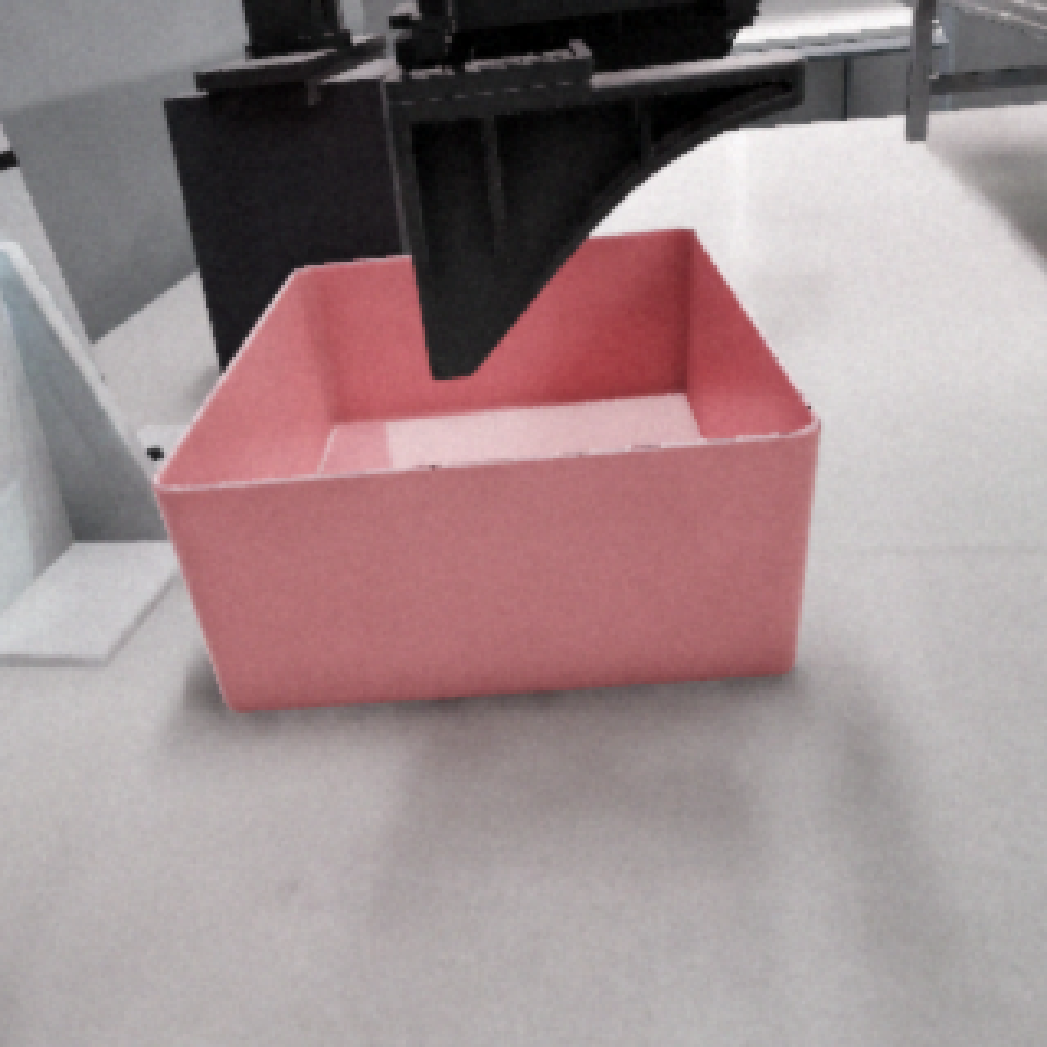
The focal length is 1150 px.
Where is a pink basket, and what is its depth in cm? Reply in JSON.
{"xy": [502, 495], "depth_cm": 39.9}
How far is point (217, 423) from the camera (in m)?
0.493
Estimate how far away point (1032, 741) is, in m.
0.386
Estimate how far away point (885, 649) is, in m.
0.443
